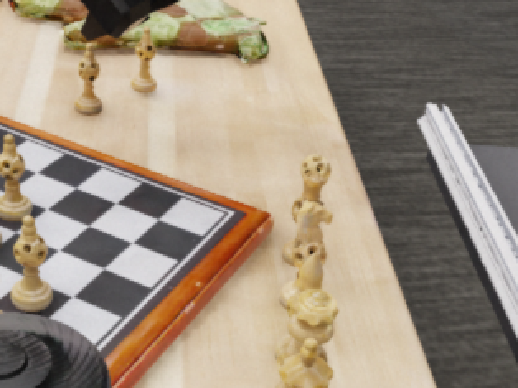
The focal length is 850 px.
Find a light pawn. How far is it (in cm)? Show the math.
Pixel: (14, 202)
Endpoints: (14, 137), (14, 221)
Span in pixels = 221 − 137 = 84 px
Actual span ≈ 6.6 cm
Depth = focal length × actual span ÷ span in pixels = 850 × 6.6 ÷ 84 = 66.8 cm
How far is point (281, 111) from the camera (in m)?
0.906
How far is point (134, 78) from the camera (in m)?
0.905
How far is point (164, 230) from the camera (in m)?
0.667
